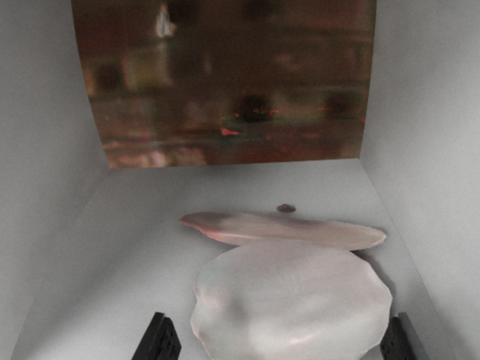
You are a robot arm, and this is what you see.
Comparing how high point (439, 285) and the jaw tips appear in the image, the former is higher.
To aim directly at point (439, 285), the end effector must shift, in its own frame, down.
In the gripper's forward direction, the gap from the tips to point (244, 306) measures 29mm.
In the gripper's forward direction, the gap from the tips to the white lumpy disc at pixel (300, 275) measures 48mm.
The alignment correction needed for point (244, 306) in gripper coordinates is 18mm to the left and 12mm down.
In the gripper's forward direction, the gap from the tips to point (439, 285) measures 31mm.
